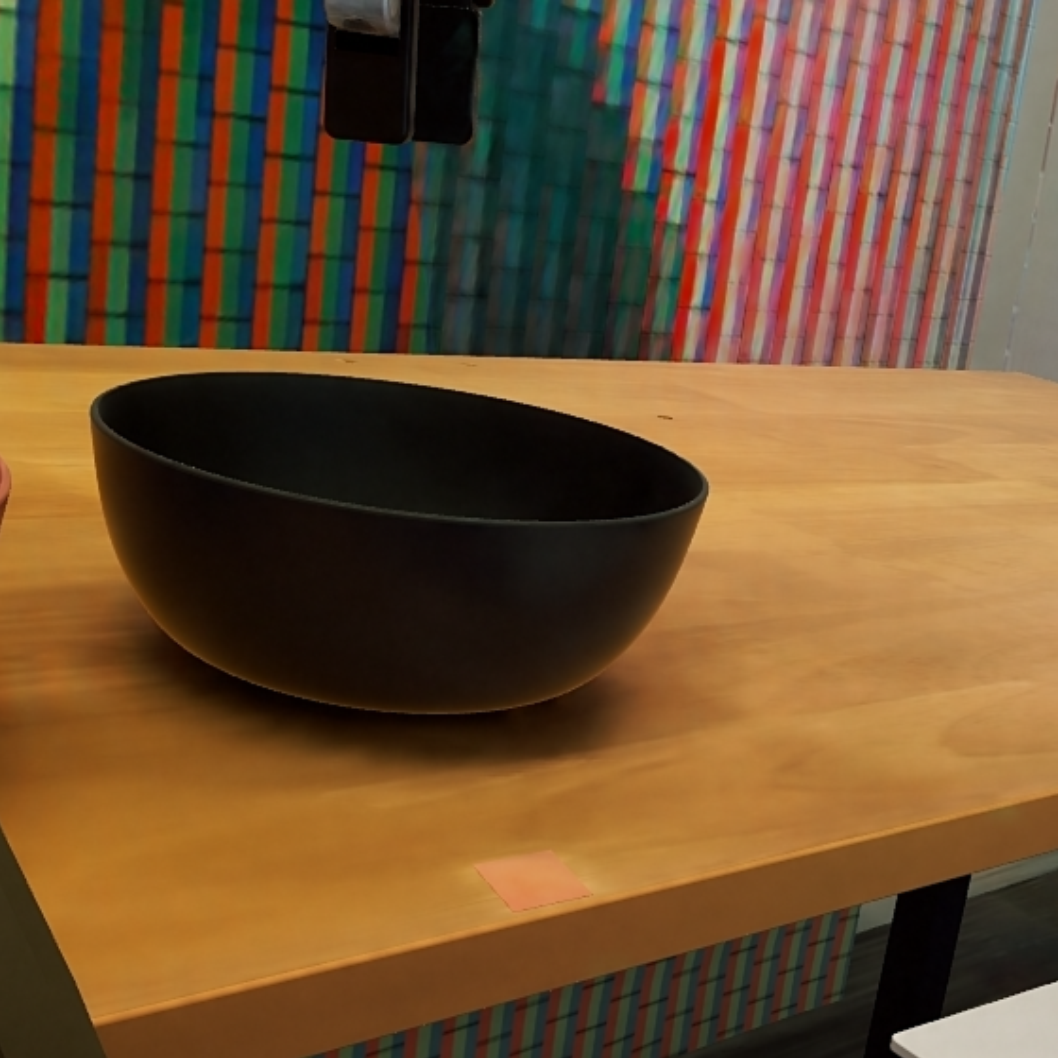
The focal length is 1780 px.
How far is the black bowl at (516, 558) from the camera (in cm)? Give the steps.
Real span ~ 14.8 cm
Edge pixels: (102, 505), (672, 587)
Span in the image = sqrt((672 - 102)**2 + (587 - 505)**2) = 576 px
Depth = focal length * real span / span in the image = 1780 * 14.8 / 576 = 45.7 cm
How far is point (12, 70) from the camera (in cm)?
106.3
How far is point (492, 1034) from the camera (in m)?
1.549
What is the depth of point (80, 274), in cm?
112.2
